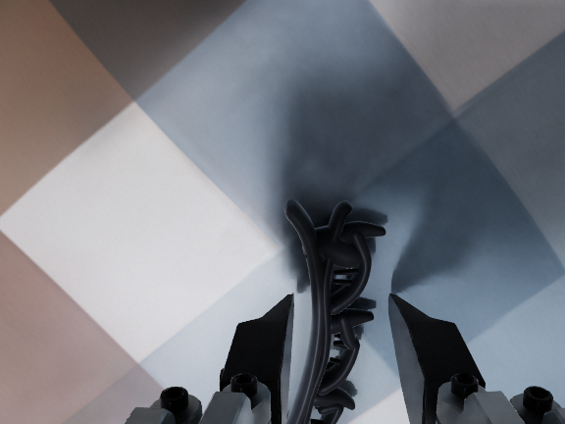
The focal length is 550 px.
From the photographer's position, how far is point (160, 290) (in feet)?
0.602

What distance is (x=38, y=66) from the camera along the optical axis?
16.5 cm

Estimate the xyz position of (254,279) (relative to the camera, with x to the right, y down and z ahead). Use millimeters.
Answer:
(-9, 22, 180)

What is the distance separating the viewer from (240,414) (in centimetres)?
9.2

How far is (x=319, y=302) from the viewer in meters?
0.168

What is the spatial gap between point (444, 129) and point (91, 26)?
10.6 cm

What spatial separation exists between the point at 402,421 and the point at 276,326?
8.3cm

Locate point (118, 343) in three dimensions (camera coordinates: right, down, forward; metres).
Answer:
(-0.055, 0.044, 0.190)

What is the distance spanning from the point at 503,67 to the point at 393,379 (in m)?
0.107

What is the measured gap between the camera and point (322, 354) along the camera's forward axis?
174mm

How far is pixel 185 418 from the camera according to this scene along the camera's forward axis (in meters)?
0.101

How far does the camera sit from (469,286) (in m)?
0.176

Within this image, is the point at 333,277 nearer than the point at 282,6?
No

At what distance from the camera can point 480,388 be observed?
10.7cm

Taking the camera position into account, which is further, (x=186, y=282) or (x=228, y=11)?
(x=186, y=282)

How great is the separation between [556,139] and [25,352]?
0.609ft
